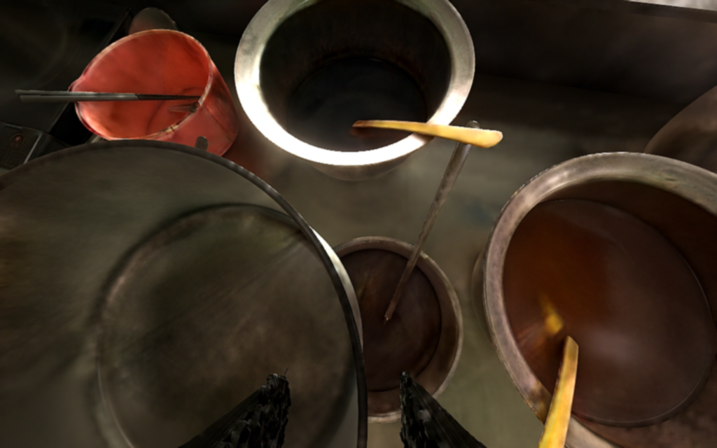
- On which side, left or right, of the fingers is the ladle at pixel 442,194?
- Right.
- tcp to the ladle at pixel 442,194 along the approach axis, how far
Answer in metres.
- 0.182 m.
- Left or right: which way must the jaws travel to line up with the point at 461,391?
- Right.
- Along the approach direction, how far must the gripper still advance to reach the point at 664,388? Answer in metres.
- 0.124 m.
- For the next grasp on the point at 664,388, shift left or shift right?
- Right.
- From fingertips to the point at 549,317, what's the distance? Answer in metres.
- 0.255 m.
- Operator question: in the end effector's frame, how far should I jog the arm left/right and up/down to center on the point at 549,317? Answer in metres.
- Right by 0.197 m, then down by 0.057 m.
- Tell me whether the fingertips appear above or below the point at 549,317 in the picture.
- Below.
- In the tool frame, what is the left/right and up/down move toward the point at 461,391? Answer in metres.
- Right by 0.135 m, then down by 0.184 m.
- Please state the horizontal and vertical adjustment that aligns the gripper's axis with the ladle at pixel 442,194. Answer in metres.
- Right by 0.095 m, then up by 0.064 m.
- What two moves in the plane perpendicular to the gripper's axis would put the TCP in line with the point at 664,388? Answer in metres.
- Right by 0.288 m, then down by 0.113 m.
